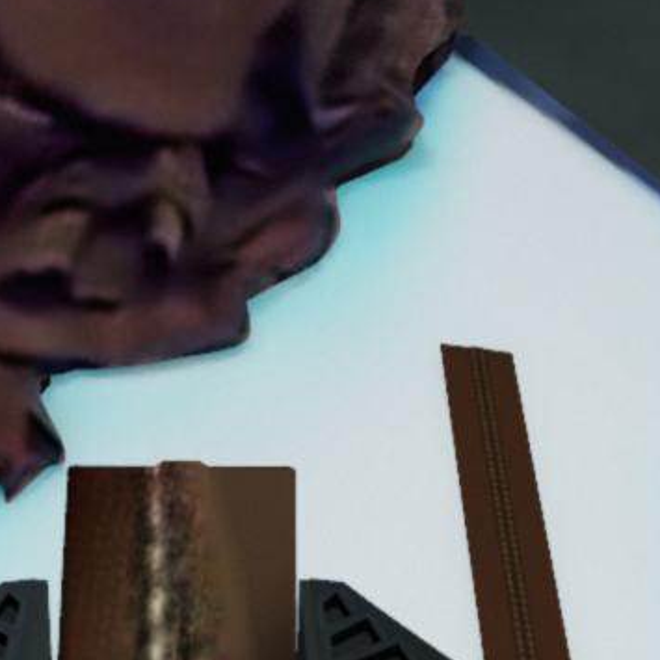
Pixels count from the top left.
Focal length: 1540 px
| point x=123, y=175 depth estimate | 57 centimetres |
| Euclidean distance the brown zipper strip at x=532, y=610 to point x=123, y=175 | 22 centimetres |
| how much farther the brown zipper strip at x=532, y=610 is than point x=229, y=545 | 30 centimetres |
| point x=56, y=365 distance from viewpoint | 54 centimetres |
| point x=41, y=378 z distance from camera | 53 centimetres |
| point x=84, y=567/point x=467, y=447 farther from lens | point x=467, y=447 |
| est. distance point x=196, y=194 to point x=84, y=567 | 42 centimetres |
